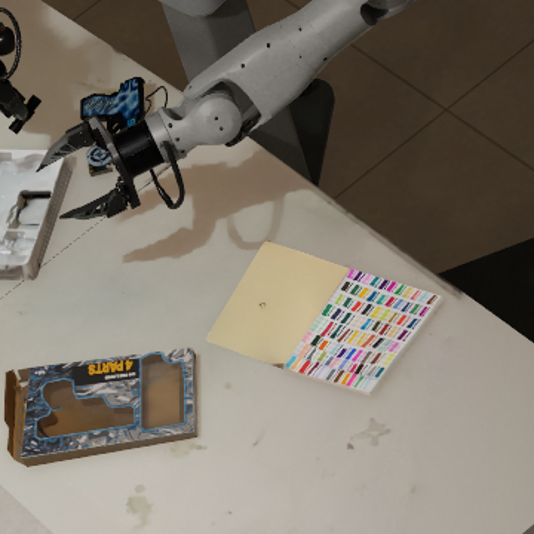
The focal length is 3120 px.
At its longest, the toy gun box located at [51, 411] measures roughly 0.29 m.
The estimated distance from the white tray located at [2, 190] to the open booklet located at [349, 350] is 0.68 m.
